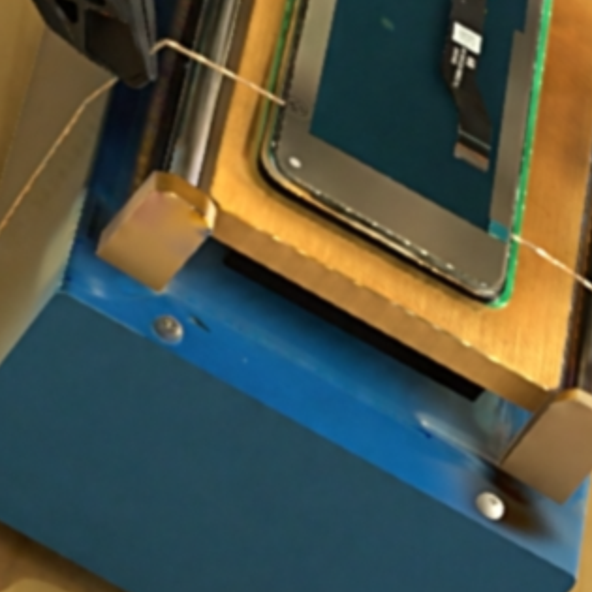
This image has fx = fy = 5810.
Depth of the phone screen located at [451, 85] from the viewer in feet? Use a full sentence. The depth of the phone screen located at [451, 85] is 5.3ft.
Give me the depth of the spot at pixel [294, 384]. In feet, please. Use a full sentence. Measured from the camera, the spot at pixel [294, 384] is 5.1ft away.
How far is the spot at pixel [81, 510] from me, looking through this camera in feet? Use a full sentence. The z-distance from the camera to the spot at pixel [81, 510] is 5.1ft.
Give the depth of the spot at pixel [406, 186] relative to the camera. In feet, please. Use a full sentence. In camera coordinates, the spot at pixel [406, 186] has a depth of 5.2ft.
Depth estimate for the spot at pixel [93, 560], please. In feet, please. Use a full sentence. The range from the camera to the spot at pixel [93, 560] is 5.2ft.
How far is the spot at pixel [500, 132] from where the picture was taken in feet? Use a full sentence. From the look of it, the spot at pixel [500, 132] is 5.3ft from the camera.
